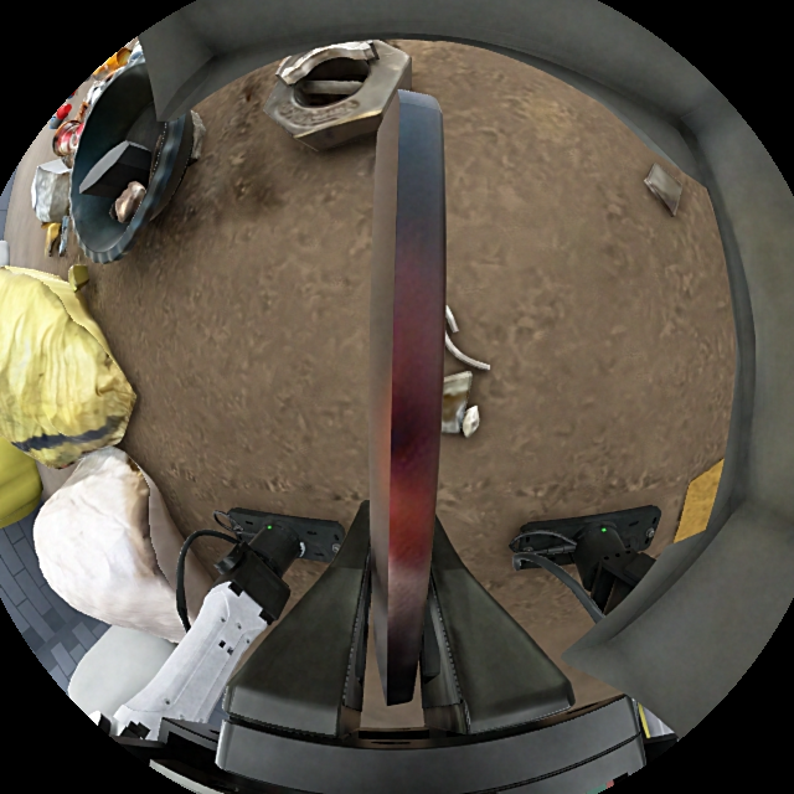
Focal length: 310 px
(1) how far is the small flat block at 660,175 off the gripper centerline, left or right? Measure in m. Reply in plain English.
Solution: The horizontal offset in the image from the tool tip to the small flat block at 660,175 is 0.289 metres to the right.
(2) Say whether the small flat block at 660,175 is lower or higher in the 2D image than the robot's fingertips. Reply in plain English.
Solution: In the 2D image, the small flat block at 660,175 appears higher than the robot's fingertips.
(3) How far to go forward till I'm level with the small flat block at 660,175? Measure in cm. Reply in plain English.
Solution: Counting only the direction the gripper points, the small flat block at 660,175 is ahead of the jaw tips by 21.4 centimetres.
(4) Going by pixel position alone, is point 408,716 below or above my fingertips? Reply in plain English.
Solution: Point 408,716 appears below the fingertips in the photo.
